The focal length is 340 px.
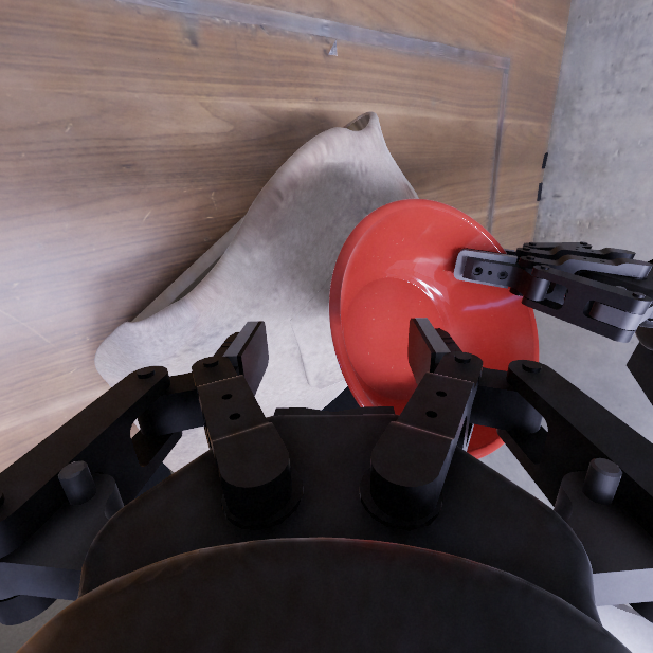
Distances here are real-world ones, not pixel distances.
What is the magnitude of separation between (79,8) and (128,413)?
37.6 cm

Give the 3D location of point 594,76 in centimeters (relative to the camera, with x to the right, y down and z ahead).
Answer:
(56.4, -52.5, 71.8)

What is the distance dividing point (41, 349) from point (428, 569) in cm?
41.6

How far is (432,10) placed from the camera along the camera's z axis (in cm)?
50.1

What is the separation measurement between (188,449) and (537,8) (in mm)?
961

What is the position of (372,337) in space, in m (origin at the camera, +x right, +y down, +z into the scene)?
(0.033, 0.007, 0.244)

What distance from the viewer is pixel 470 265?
23.6 centimetres

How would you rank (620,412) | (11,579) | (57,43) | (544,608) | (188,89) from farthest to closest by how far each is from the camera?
1. (620,412)
2. (188,89)
3. (57,43)
4. (11,579)
5. (544,608)

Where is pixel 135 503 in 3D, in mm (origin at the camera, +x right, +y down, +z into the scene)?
(-35, 33, 64)

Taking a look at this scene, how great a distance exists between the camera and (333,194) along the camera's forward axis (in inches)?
12.39

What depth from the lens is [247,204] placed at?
41.5 cm

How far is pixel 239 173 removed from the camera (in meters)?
0.400

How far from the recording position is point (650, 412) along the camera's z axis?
796 millimetres

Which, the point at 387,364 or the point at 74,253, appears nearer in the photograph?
the point at 387,364

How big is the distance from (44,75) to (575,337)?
1.081 m

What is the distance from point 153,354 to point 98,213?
0.154 meters

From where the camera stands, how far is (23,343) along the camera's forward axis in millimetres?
325

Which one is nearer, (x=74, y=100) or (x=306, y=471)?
(x=306, y=471)

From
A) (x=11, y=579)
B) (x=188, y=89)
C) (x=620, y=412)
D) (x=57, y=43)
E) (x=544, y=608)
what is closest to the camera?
(x=544, y=608)

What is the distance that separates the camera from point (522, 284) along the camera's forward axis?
0.221 meters

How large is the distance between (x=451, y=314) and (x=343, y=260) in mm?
130

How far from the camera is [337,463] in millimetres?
71

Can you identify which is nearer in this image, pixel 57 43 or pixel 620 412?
pixel 57 43
